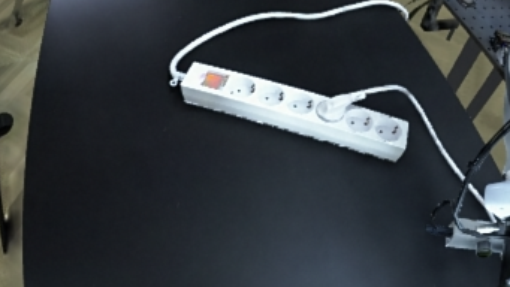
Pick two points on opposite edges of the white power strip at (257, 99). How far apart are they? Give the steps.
True size: about 34.8 cm
Opposite edges: (173, 75), (406, 143)
Size in the image = sqrt((406 - 173)^2 + (143 - 75)^2) = 243 px
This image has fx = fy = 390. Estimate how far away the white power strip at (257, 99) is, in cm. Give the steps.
Depth = focal length * true size / size in the image = 390 * 34.8 / 243 = 55.9 cm
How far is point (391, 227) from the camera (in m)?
0.483
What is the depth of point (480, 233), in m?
0.330
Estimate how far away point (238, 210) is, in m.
0.486
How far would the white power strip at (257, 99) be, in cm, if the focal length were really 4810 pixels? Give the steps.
Depth = focal length * true size / size in the image = 4810 * 34.8 / 243 = 688.8 cm
